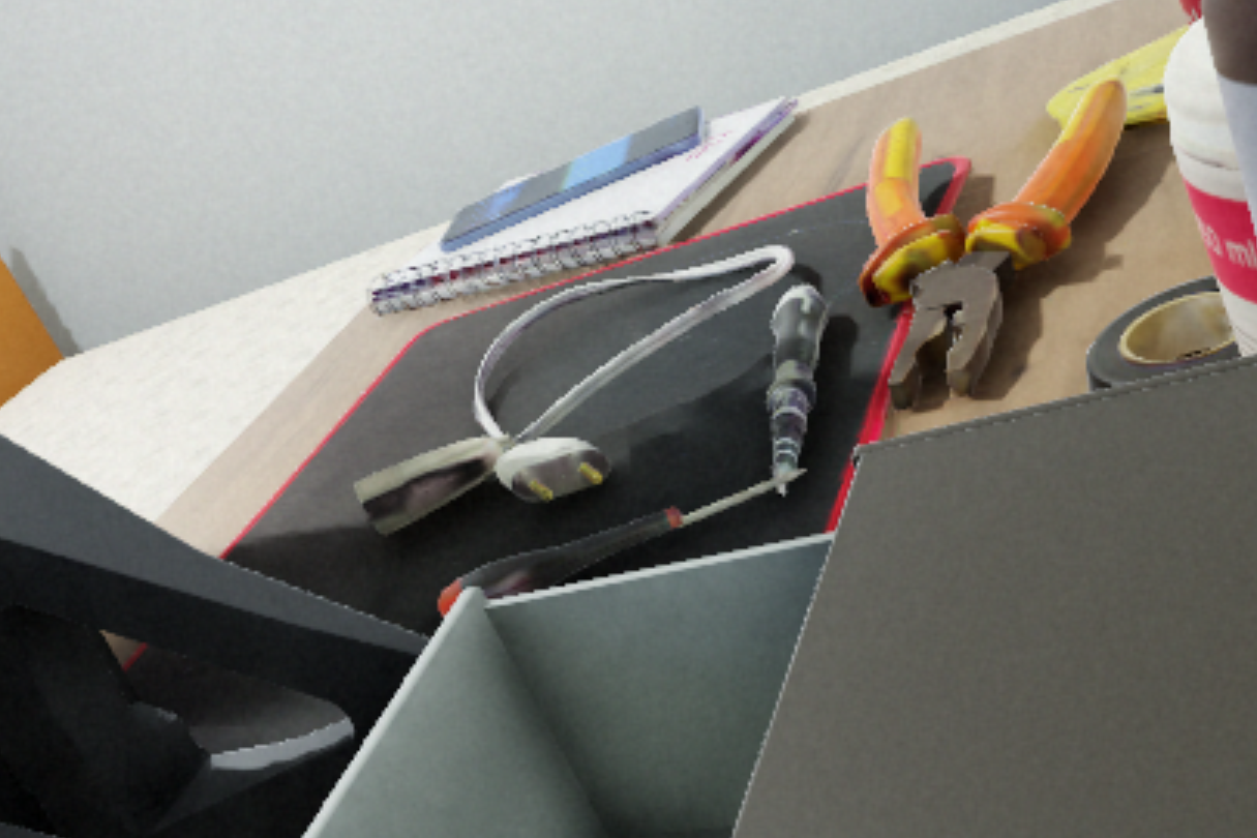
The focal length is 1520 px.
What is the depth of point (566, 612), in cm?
15.1
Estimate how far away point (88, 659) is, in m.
0.19
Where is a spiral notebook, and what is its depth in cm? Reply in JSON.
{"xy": [622, 209], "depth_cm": 80.2}
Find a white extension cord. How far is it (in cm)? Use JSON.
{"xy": [522, 464], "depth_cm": 54.3}
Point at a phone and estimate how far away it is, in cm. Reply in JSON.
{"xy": [522, 206], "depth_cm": 88.4}
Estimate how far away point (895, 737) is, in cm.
9.7
